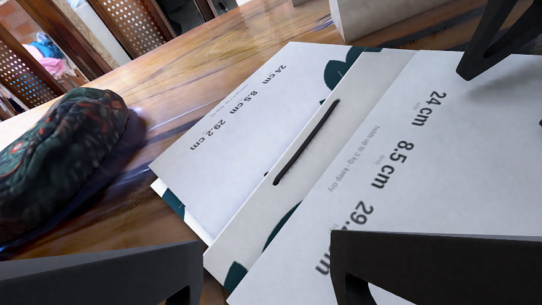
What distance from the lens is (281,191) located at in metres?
0.190

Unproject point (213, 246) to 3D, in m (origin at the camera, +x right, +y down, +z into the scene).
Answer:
(-0.039, 0.063, 0.179)

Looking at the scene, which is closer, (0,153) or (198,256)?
(198,256)

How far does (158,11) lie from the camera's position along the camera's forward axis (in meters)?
0.645

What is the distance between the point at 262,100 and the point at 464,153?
18.6 cm

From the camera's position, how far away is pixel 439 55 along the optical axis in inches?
8.59

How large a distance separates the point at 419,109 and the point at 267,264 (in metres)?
0.145

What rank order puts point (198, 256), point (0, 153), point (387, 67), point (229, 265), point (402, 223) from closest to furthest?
point (198, 256) → point (402, 223) → point (229, 265) → point (387, 67) → point (0, 153)

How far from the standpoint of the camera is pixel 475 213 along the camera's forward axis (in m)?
0.134

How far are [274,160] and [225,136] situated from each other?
7.0 cm

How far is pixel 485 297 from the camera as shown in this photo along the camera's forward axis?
0.094 feet

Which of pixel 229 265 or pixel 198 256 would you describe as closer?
pixel 198 256

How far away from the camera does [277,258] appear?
15.3 cm

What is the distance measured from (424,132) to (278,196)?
104 millimetres

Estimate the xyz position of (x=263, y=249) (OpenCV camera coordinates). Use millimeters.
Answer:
(-5, 60, 165)

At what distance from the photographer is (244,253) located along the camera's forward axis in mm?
168

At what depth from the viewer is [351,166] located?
17.7cm

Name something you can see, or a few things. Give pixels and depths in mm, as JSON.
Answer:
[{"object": "dark floral pouch", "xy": [66, 150], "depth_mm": 292}]
